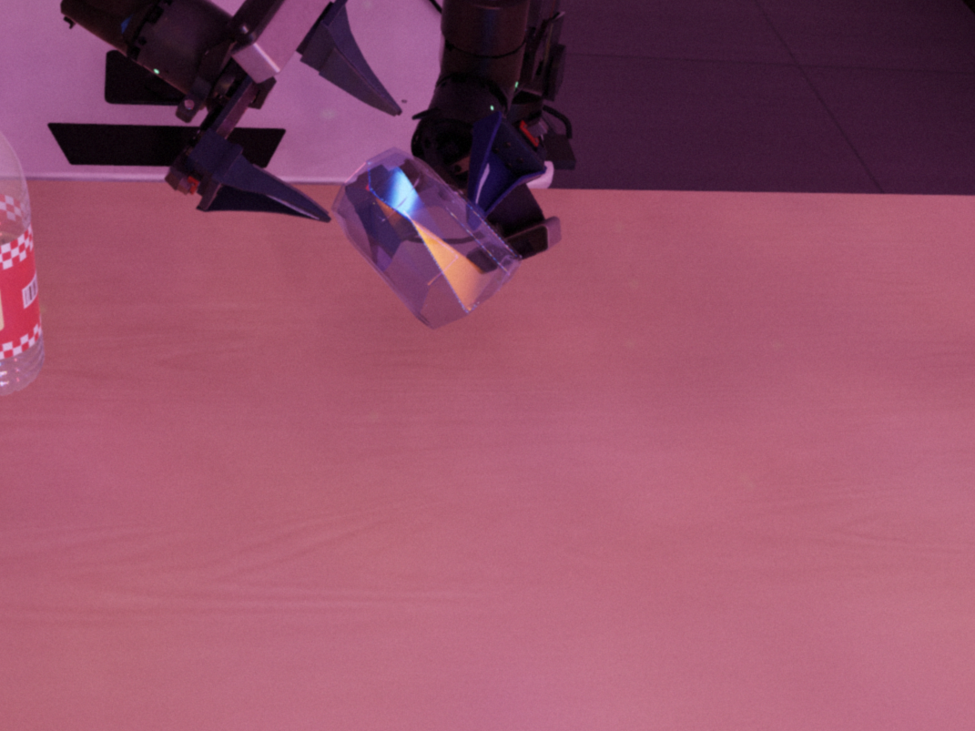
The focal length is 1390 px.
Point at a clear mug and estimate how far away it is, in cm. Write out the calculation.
Location: (380, 219)
Edge pixels: (358, 168), (482, 302)
Apparent span = sqrt((482 - 358)^2 + (302 - 168)^2) = 183 px
Actual span: about 12.1 cm
Depth = focal length * actual span / apparent span = 1390 * 12.1 / 183 = 91.9 cm
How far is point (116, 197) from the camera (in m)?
1.137
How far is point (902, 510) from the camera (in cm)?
101.0
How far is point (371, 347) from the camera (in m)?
1.048
